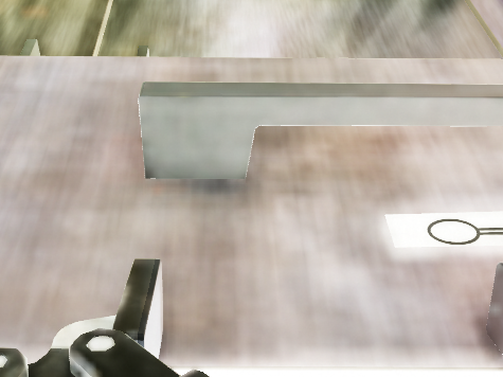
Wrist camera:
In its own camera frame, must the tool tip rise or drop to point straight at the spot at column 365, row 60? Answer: up
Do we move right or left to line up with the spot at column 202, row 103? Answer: left
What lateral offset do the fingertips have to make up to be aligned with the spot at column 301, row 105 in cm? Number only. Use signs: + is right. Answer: -0.3
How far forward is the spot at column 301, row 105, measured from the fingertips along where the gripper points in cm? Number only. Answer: 2.4
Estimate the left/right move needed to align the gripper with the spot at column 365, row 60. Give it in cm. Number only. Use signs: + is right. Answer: 3.6
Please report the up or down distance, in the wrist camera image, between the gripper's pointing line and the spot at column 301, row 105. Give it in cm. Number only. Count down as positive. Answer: -4.3
